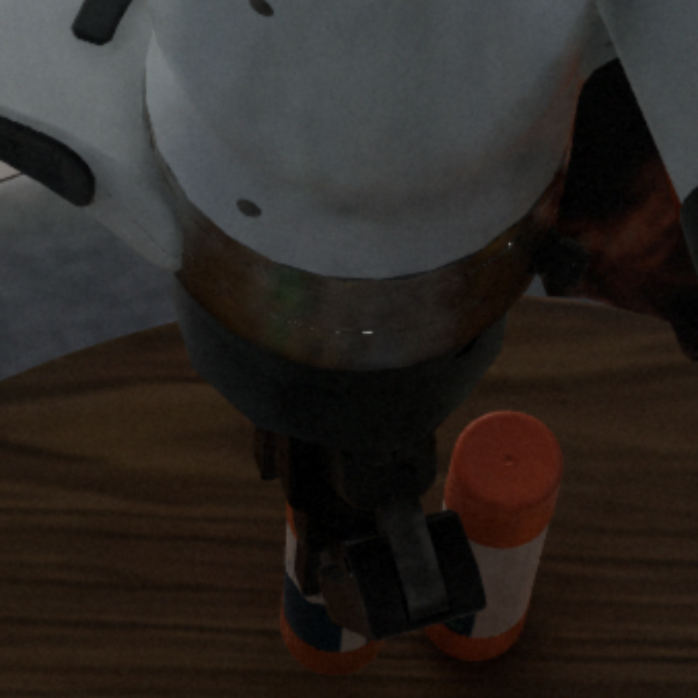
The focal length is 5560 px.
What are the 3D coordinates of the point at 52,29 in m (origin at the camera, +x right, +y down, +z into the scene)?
(-0.062, -0.066, 1.157)

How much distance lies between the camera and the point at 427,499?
147.4cm

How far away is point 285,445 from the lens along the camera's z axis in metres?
1.250

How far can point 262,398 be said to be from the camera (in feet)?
3.925

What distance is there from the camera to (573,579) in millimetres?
1467

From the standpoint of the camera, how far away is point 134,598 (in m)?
1.457

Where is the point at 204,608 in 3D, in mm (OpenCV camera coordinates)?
(-38, 68, 1457)

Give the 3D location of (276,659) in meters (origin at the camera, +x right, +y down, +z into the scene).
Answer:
(-0.019, 0.081, 1.453)

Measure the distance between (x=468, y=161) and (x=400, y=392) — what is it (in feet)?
0.398

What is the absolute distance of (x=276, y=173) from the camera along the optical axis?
1085 mm

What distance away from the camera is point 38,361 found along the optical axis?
2006mm

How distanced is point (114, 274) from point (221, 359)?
83.0 cm

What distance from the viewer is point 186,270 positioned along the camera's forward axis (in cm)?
115.3

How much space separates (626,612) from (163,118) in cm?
38.2

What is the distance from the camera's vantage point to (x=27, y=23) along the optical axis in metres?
1.159
